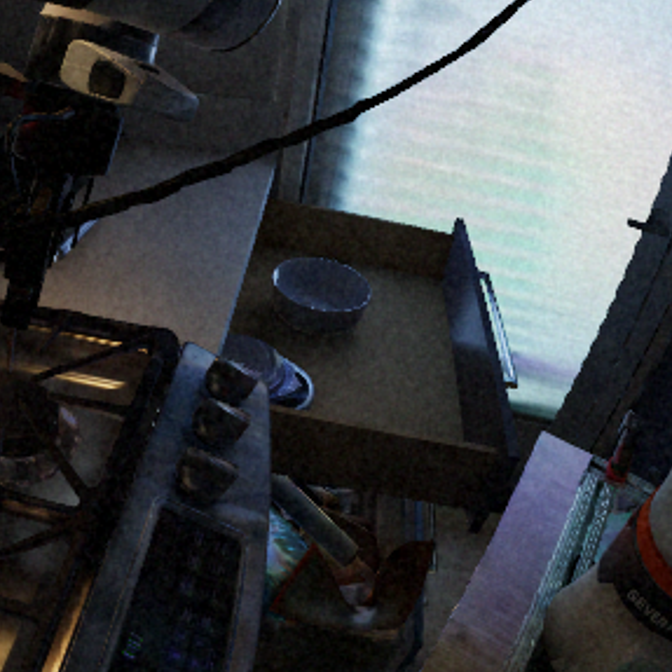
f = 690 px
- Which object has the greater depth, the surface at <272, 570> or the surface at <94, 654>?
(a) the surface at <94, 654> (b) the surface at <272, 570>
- b
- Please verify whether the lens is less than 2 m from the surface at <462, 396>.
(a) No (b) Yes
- b
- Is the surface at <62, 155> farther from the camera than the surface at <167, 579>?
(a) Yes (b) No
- b
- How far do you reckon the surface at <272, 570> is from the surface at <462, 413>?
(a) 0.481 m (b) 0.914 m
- a
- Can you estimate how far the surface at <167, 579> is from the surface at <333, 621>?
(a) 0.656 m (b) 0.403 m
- a
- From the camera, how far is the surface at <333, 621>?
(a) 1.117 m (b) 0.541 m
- a
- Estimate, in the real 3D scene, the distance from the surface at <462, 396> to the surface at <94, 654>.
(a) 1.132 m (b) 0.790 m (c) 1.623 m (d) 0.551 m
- b
